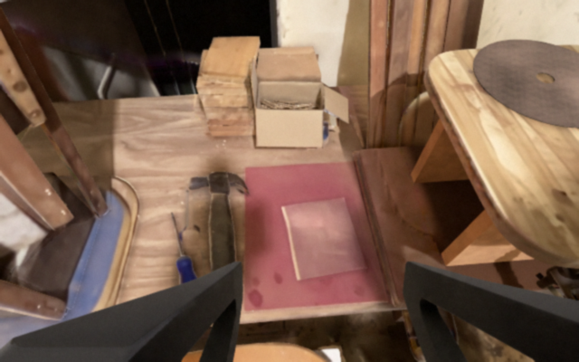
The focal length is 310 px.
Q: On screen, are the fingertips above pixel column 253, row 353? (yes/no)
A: Yes.
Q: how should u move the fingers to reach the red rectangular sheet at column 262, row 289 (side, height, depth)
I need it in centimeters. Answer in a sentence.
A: I'd say 5.4 cm to the left, 22.4 cm down and 32.0 cm forward.
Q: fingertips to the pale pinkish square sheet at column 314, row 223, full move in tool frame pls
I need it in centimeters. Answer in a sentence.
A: Using the gripper's own axes, the move from the fingertips to the pale pinkish square sheet at column 314, row 223 is 3.1 cm to the right, 15.1 cm down and 40.4 cm forward.
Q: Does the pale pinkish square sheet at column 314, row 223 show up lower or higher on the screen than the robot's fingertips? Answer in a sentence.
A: The pale pinkish square sheet at column 314, row 223 is higher in the image.
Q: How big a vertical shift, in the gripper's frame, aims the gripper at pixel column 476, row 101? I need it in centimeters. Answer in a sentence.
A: Moving 5.8 cm up aligns it.
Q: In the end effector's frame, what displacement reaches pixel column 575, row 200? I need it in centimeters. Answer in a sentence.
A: The hand-frame displacement from the fingertips to pixel column 575, row 200 is 26.8 cm to the right, 3.4 cm down and 18.7 cm forward.
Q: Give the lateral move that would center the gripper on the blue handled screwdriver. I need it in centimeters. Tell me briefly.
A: 16.7 cm to the left.
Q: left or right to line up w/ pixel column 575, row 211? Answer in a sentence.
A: I'd say right.
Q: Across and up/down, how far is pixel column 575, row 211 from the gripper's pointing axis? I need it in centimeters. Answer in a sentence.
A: In the gripper's own frame, pointing the fingers straight at pixel column 575, row 211 calls for a shift of 26.2 cm to the right and 4.1 cm down.
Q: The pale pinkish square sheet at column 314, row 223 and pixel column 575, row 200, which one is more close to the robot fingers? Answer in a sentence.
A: The answer is pixel column 575, row 200.
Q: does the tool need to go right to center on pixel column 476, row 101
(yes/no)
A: yes
